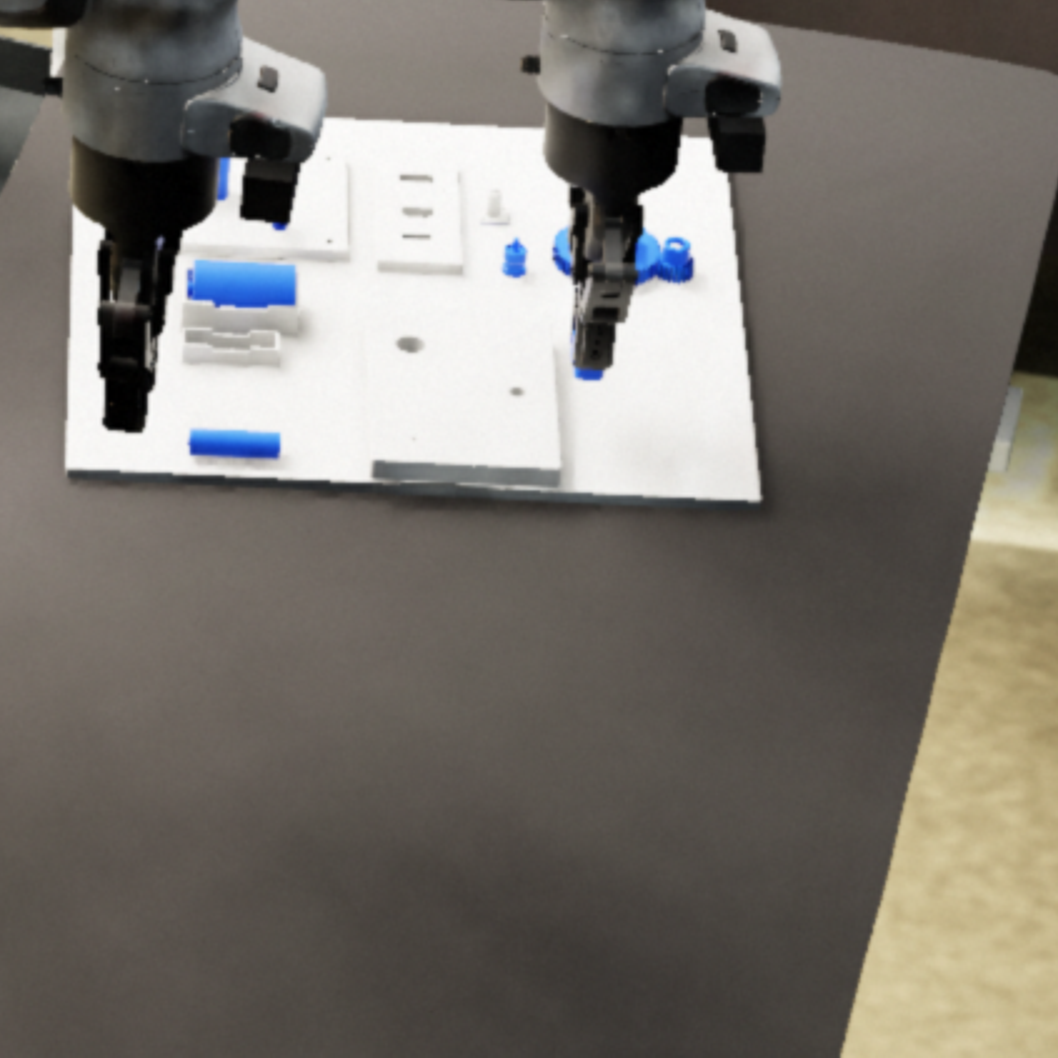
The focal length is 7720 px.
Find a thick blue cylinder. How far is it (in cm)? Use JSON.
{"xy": [281, 278], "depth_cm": 435.5}
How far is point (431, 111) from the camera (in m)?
4.60
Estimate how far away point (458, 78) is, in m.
4.63
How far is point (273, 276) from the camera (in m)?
4.36
